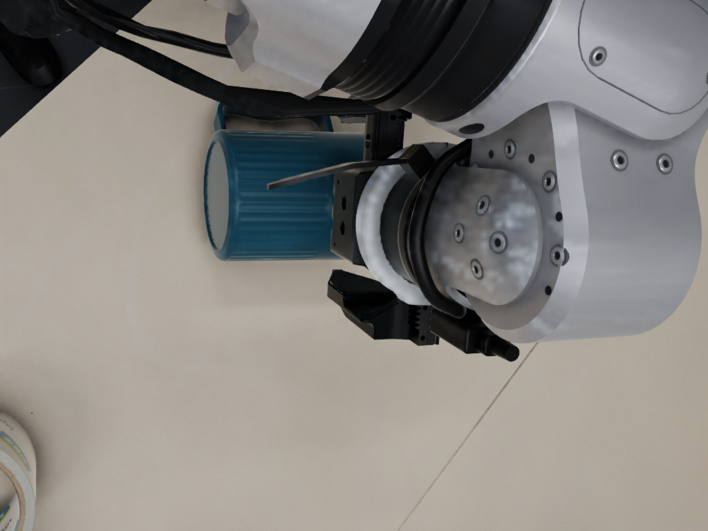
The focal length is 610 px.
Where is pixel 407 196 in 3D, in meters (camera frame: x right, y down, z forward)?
(0.019, -0.024, 0.212)

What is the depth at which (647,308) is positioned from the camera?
156 mm

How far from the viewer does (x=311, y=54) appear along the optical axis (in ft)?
0.388

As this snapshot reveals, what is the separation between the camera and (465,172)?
0.176 metres

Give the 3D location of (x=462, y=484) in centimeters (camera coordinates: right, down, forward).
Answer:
(9.1, 18.4, 51.8)

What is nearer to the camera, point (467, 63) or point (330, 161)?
point (467, 63)

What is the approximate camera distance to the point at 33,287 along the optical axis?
1.160 feet

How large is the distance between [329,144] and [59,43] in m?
0.882

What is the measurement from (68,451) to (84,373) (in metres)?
0.049

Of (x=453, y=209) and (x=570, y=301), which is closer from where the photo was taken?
(x=570, y=301)

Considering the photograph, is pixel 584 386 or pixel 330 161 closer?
pixel 330 161

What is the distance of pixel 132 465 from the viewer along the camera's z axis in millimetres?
391

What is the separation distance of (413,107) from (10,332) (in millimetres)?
305

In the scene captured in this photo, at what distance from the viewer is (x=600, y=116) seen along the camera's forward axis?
138 mm

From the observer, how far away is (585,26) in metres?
0.125

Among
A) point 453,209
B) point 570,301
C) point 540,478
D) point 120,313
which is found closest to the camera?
point 570,301

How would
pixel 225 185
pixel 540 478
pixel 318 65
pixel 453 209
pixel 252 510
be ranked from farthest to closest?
pixel 540 478 > pixel 252 510 > pixel 225 185 > pixel 453 209 > pixel 318 65

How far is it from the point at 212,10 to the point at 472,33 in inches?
11.97

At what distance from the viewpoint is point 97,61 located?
13.97 inches

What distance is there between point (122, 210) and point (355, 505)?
278 mm

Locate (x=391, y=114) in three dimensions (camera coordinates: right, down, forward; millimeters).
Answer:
(15, -61, 248)

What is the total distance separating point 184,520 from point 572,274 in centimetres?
35.7

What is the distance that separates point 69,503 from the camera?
376mm
